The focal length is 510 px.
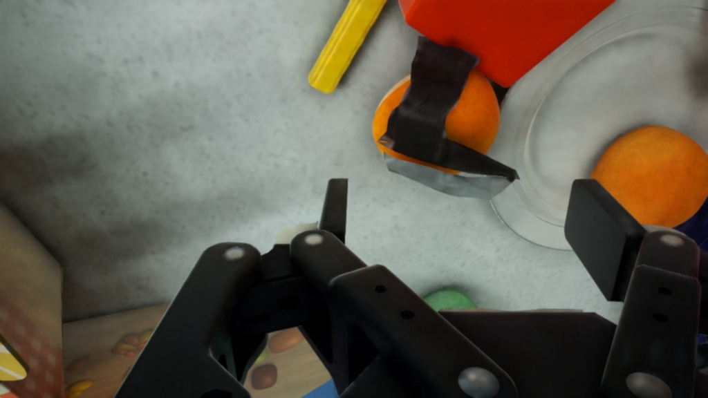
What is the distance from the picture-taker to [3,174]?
0.240m

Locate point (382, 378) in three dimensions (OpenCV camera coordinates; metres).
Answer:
(0.005, 0.031, 0.086)

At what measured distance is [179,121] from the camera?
23.7 cm

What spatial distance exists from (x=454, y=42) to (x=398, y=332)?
154 millimetres

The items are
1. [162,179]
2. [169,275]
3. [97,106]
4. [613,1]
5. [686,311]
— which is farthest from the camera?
[169,275]

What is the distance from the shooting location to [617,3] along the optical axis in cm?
21.6

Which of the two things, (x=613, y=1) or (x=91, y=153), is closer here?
(x=613, y=1)

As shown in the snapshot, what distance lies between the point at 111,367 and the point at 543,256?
0.266 m

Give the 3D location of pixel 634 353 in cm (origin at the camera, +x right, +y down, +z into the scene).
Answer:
(4.5, 2.5, 8.2)

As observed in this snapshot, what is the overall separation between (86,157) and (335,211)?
0.523ft

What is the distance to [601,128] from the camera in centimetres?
27.4

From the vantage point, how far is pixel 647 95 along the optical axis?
0.265 metres

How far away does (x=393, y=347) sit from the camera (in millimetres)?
85

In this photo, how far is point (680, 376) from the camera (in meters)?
0.077

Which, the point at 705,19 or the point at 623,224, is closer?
the point at 623,224

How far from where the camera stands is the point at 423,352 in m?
0.082

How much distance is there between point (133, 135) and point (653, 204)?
25.8 cm
